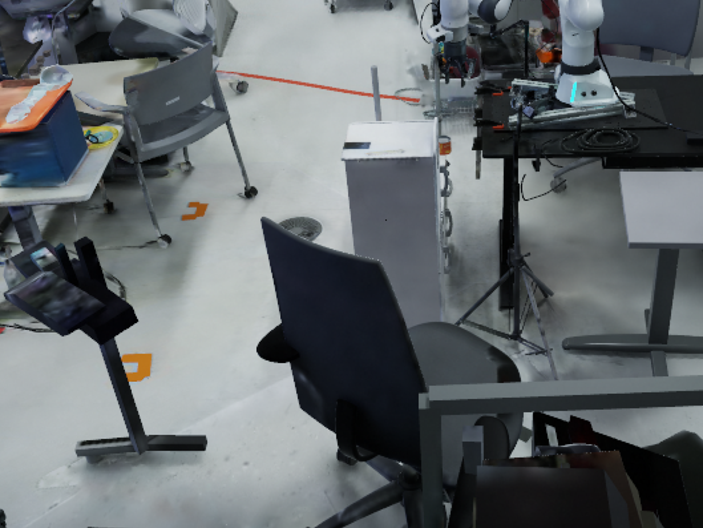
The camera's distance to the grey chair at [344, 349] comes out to eight feet.
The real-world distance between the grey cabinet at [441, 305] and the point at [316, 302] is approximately four feet.
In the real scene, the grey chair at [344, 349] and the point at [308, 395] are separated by one foot, point to point.
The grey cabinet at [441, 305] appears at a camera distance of eleven feet.
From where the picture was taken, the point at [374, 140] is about eleven feet away.
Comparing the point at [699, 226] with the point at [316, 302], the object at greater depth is the point at [699, 226].
